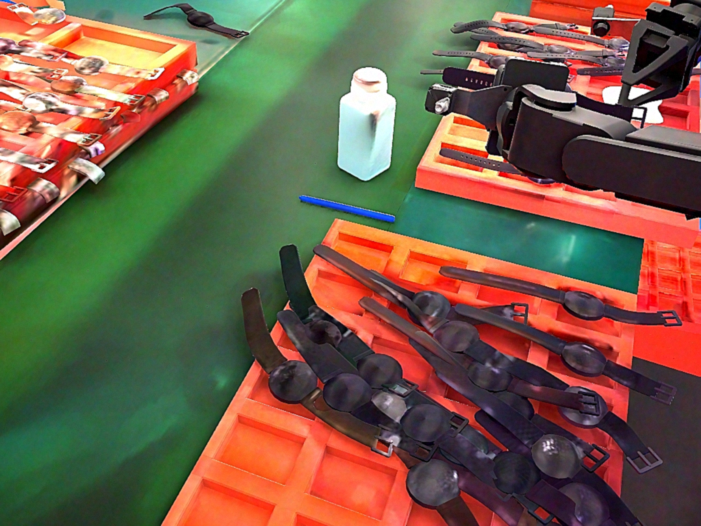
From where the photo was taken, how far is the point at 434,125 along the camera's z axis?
1.124 m

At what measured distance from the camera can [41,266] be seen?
86.4 centimetres

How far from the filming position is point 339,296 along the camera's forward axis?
0.825m

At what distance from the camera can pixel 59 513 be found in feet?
2.101

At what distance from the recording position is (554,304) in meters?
0.813

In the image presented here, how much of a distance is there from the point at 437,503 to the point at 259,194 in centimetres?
48.8

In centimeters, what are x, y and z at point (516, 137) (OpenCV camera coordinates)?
(15.5, -11.7, 73.1)

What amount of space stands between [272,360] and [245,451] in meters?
0.091

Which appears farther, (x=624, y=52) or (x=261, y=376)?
(x=624, y=52)

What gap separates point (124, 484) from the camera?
0.663 meters

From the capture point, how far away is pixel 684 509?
3.989 ft

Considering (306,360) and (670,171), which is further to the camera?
(306,360)

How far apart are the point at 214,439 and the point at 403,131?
587 mm

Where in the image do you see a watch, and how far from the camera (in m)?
[621, 60], 1.228 m

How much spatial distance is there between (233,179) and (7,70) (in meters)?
0.332

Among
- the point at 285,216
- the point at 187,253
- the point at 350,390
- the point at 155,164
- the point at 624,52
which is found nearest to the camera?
the point at 350,390

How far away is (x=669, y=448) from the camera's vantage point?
4.271 feet

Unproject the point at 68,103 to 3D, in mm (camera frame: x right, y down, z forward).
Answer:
(-354, -200, 984)
